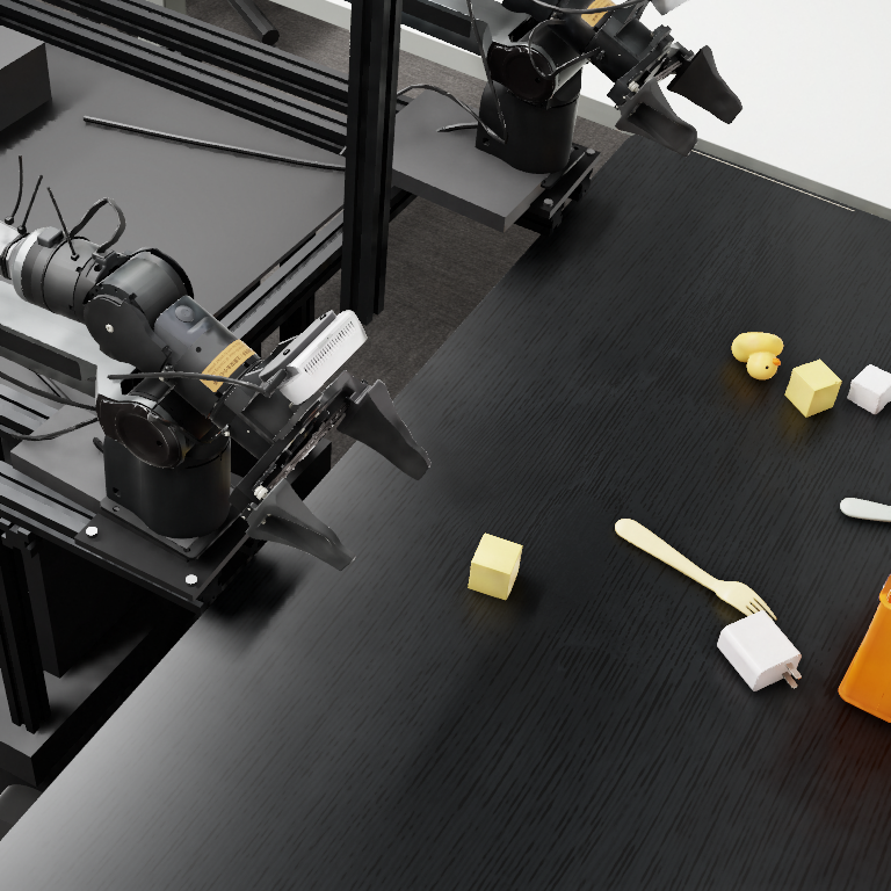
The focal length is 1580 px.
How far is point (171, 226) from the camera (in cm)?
157.7
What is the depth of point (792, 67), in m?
1.90
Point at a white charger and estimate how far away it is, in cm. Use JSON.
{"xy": [753, 637], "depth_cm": 125.9}
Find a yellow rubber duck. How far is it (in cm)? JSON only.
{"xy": [750, 343], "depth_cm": 150.1}
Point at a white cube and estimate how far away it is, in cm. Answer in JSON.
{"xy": [873, 393], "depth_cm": 147.8}
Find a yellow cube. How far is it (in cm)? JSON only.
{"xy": [501, 574], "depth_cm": 128.1}
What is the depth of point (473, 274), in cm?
273.9
